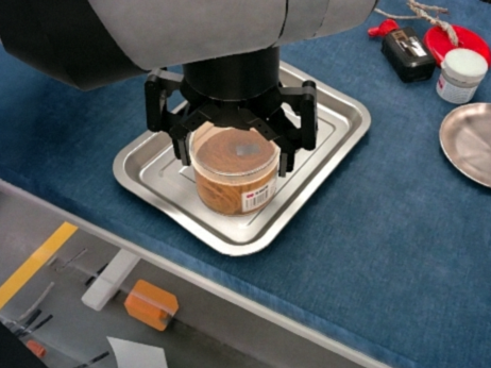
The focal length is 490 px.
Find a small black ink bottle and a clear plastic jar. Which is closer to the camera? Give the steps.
Small black ink bottle: pixel (411, 67), depth ~ 61.4 cm
Clear plastic jar: pixel (212, 198), depth ~ 46.9 cm
Compare the depths: 46.9 < 61.4
Closer to the camera: clear plastic jar
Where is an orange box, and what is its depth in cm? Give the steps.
Location: (145, 299)
Edges: (129, 294), (173, 315)
Size in the image = sqrt((173 - 129)**2 + (315 - 294)**2) = 49 px
Actual size ~ 11.3 cm
Depth = focal length * actual size / size in the image = 490 * 11.3 / 49 = 113.0 cm
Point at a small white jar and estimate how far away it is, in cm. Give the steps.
Location: (463, 94)
Edges: (436, 83), (473, 93)
Size in the image = sqrt((473 - 436)**2 + (93 - 83)**2) = 38 px
Actual size ~ 4.7 cm
Depth = focal length * actual size / size in the image = 490 * 4.7 / 38 = 60.6 cm
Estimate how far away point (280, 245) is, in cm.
47.6
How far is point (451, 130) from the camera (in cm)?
58.8
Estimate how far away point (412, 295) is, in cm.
45.7
